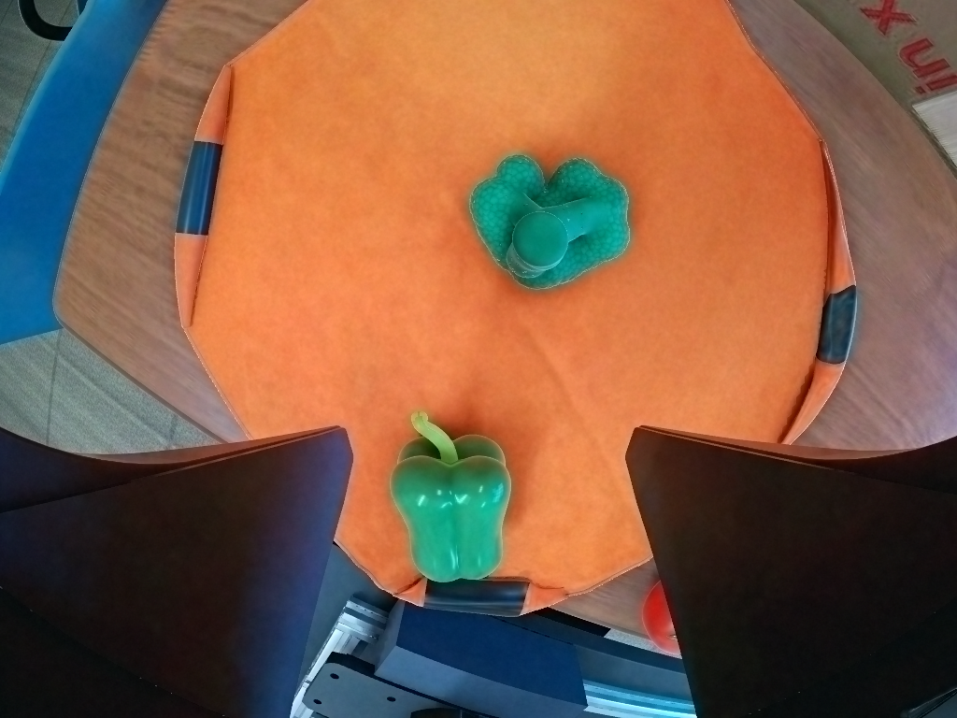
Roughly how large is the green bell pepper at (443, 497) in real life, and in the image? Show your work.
Real span ≈ 4.3 cm
Endpoints: (390, 491), (507, 506)
Span in pixels = √((507 - 390)² + (506 - 491)²) = 118 px
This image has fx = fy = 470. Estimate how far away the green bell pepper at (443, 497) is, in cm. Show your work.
Distance from the camera = focal length · real span / span in pixels = 470 · 4.3 / 118 = 17.1 cm
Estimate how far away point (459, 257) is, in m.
0.181
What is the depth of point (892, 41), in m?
0.129
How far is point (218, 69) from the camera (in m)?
0.163
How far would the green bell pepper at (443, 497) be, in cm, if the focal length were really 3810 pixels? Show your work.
Distance from the camera = focal length · real span / span in pixels = 3810 · 4.3 / 118 = 138.8 cm
